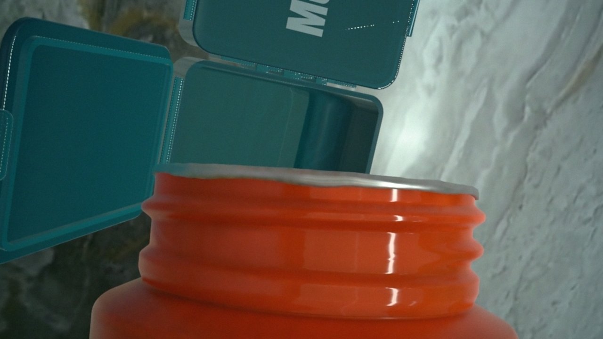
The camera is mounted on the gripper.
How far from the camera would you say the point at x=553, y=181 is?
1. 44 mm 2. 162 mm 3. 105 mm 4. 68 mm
2
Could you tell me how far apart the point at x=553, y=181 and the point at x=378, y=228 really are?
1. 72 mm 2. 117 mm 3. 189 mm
2
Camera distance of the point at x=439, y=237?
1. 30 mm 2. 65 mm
2
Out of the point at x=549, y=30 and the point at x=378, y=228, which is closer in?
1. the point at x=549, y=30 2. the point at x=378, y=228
2
